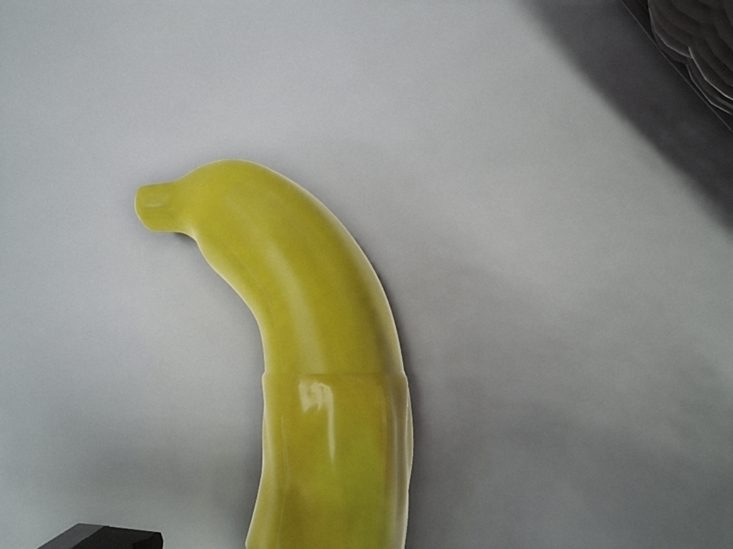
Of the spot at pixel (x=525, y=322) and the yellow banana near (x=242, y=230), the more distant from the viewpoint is the spot at pixel (x=525, y=322).
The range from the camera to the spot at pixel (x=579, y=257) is 133 millimeters.
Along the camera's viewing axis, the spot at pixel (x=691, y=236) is 133 millimeters out.
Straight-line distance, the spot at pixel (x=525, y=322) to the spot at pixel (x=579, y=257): 25 millimeters.
